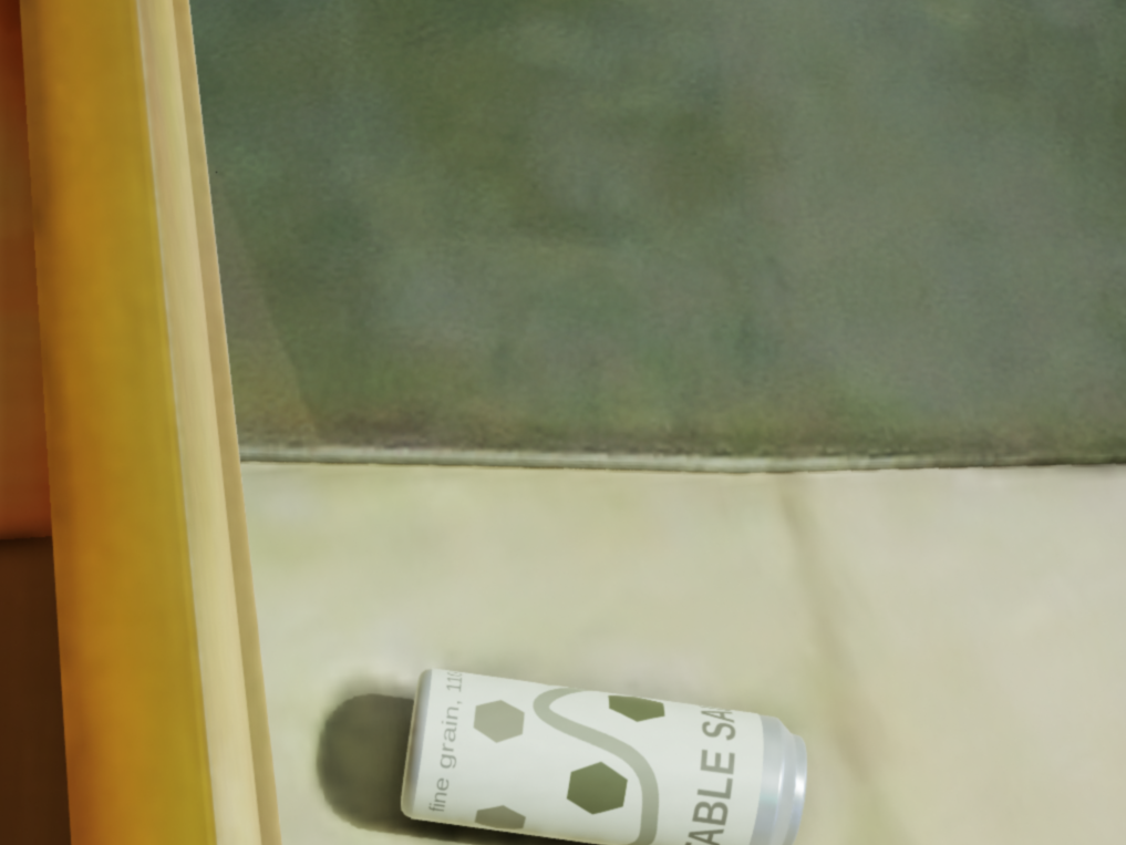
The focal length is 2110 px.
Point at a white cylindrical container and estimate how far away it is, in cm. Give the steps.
Pixel: (534, 756)
Opposite edges: (408, 741), (804, 796)
Apparent size = √((804 − 408)² + (796 − 741)²) = 400 px
Actual size ≈ 9.7 cm
Depth = focal length × actual size / apparent size = 2110 × 9.7 / 400 = 51.2 cm
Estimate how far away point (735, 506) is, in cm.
58.9
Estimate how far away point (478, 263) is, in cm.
61.2
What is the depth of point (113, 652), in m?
0.173
